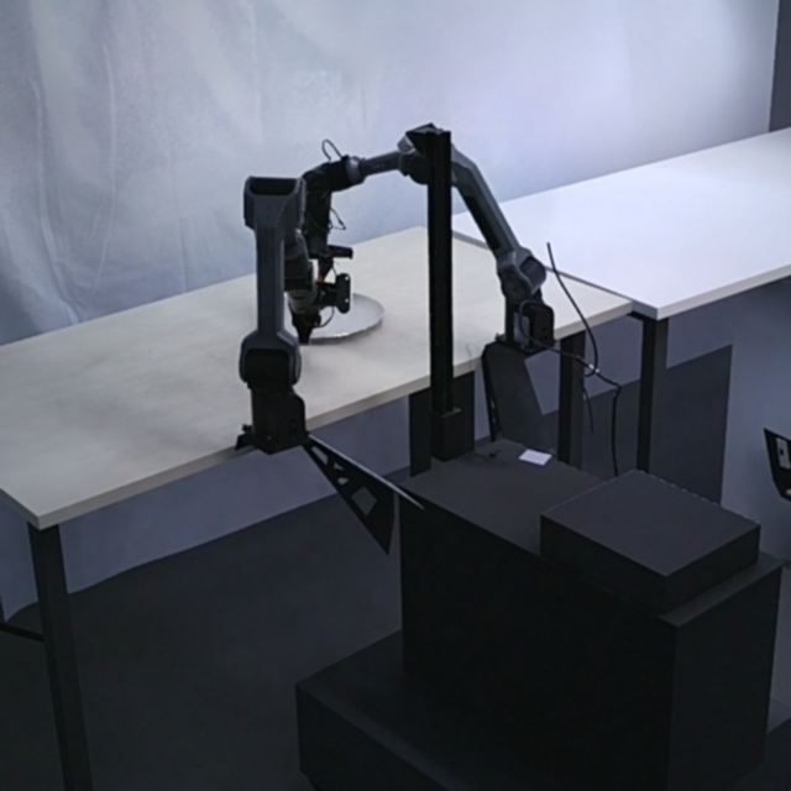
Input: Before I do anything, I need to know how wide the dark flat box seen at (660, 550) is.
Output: roughly 0.29 metres
